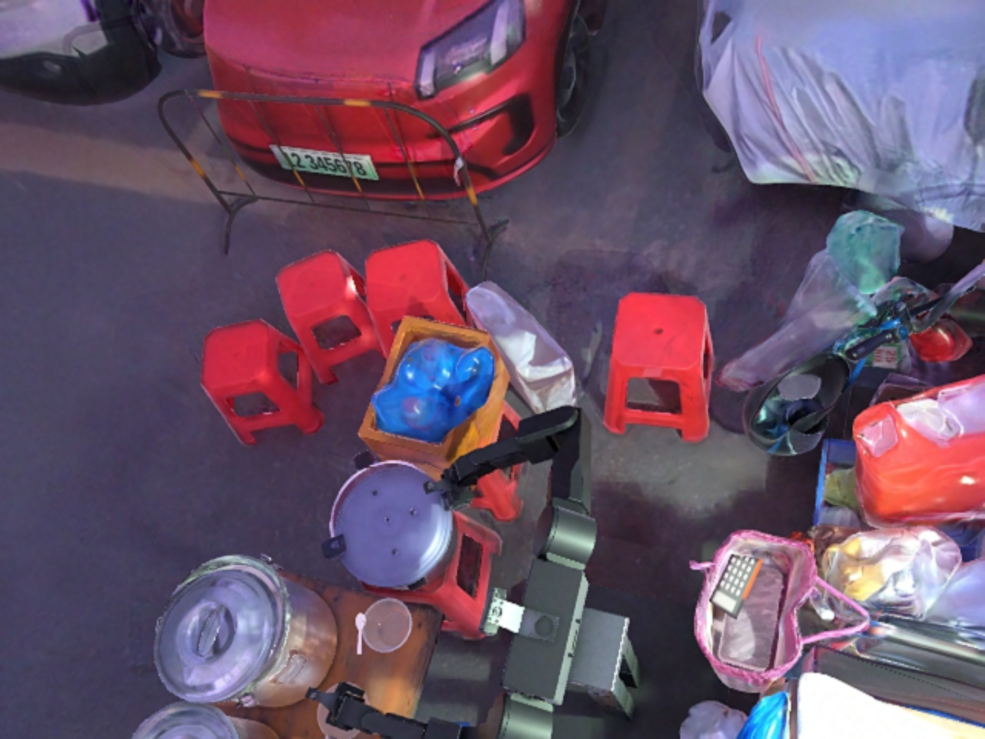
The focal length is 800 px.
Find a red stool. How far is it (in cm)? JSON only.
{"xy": [225, 368], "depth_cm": 308.8}
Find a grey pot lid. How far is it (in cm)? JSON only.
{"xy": [399, 527], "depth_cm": 228.0}
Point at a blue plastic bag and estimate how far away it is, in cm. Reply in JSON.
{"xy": [430, 370], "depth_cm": 241.3}
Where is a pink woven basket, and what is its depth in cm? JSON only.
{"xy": [737, 596], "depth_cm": 203.8}
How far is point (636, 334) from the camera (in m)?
2.754
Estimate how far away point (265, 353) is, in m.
3.086
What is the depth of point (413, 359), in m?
2.426
